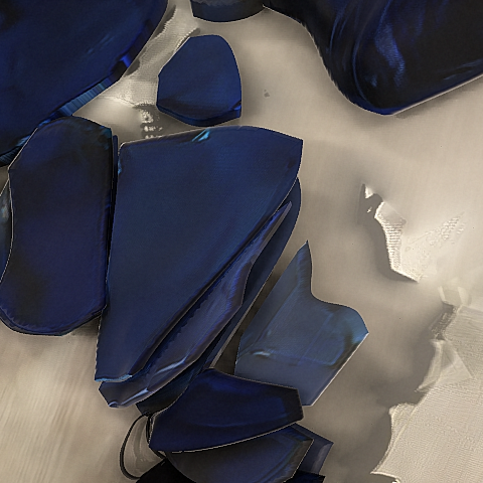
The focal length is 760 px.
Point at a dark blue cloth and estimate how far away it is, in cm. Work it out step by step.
Position in the image: (192, 424)
Edges: (151, 421), (297, 388)
Size in pixels = sqrt((297 - 151)^2 + (421 - 388)^2) = 150 px
Physical size ≈ 11.1 cm
Distance = focal length * physical size / size in pixels = 760 * 11.1 / 150 = 56.2 cm
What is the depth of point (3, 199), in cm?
63.0
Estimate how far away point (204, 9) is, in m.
0.693
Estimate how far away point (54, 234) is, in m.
0.611
